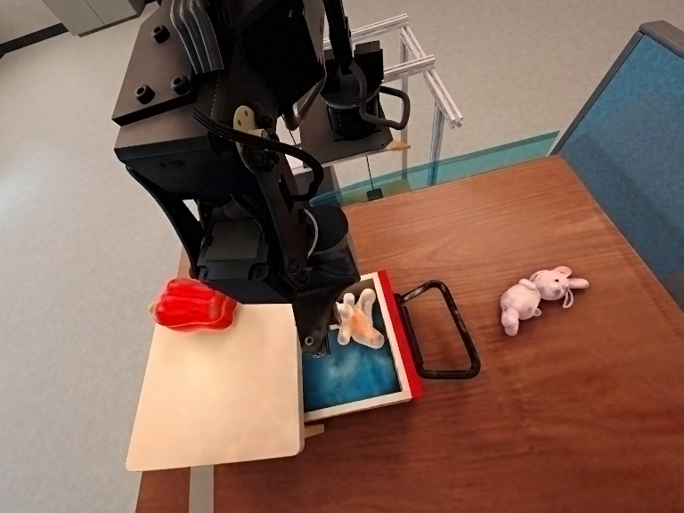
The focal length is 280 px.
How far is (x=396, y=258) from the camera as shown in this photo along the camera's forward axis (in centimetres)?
37.3

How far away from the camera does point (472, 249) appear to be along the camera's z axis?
35.8 cm

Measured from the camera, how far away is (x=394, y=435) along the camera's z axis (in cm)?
28.0

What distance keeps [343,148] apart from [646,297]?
44.3 cm

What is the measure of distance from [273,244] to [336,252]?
38 millimetres

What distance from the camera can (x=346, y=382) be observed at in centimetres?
27.0

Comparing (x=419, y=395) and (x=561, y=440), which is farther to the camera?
(x=561, y=440)

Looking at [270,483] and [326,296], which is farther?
[270,483]

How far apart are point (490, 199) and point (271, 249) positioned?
378 millimetres

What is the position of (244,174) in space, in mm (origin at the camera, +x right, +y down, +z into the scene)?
(-30, -25, 84)

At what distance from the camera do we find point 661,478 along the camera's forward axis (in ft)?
0.75

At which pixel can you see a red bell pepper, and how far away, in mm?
(215, 308), 233 mm

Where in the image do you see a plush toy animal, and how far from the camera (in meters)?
[364, 335], 0.267 meters

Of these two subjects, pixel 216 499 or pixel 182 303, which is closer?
pixel 182 303

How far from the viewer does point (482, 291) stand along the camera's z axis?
33.0cm

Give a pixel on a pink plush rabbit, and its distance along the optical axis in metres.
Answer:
(552, 289), 0.282 metres

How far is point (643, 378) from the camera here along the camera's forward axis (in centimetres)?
26.3

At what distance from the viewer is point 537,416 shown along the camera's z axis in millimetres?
265

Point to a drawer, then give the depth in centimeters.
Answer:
(403, 350), 23.6 centimeters

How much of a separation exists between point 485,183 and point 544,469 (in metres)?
0.34

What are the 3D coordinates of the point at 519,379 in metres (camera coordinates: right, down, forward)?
(0.182, 0.126, 0.281)
